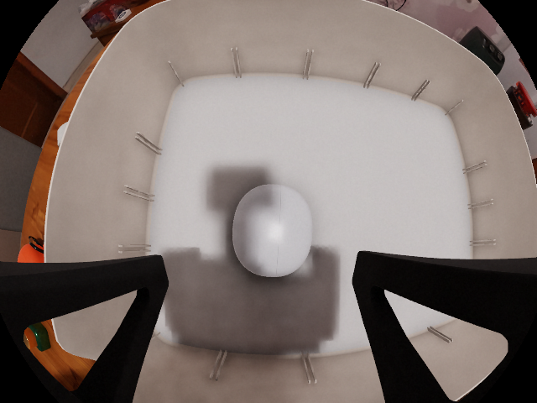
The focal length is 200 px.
### How about the white oval earbud case at pixel (x=263, y=217), does it exceed 9 cm across?
no

